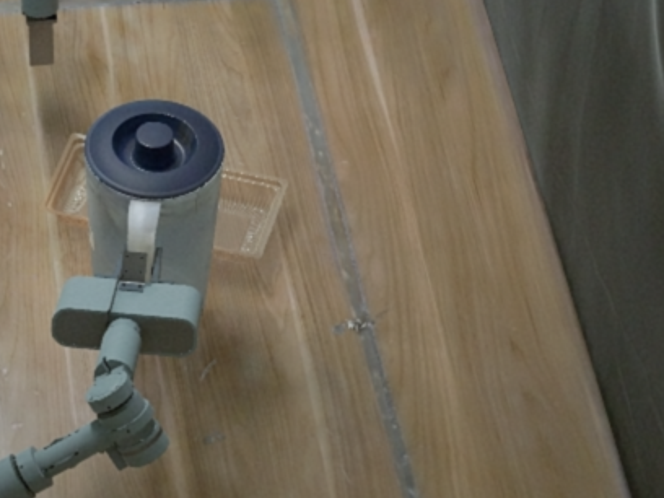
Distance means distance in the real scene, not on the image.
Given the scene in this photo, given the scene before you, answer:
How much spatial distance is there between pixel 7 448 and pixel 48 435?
0.05 metres

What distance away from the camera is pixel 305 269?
11.997 ft

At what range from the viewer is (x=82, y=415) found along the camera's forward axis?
3.48 meters

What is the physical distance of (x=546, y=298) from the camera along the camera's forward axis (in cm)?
364.6

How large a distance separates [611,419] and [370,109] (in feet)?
1.83

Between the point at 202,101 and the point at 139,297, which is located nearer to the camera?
the point at 139,297

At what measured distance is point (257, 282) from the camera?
11.933 feet

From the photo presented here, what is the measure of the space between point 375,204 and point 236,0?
0.41m

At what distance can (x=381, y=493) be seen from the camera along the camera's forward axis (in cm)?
342.3

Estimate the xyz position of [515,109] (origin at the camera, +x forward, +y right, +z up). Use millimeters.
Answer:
(3872, 240, 182)

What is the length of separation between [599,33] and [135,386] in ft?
2.26

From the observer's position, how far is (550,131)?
3690 mm

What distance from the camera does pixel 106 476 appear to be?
341.7cm

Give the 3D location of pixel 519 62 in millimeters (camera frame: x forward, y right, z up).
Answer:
(3821, 243, 241)

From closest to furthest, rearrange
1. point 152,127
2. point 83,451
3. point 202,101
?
point 83,451, point 152,127, point 202,101

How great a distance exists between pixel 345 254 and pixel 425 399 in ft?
0.82

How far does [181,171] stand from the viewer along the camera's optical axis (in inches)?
131.73

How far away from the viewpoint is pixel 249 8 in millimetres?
3976

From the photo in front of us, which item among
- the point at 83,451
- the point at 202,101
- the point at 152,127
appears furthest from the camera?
the point at 202,101

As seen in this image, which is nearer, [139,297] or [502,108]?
[139,297]

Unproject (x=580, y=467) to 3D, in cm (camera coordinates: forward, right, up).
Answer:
(346.6, 29.1, -25.6)

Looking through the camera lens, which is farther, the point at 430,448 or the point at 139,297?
the point at 430,448

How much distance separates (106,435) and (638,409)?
2.316 ft
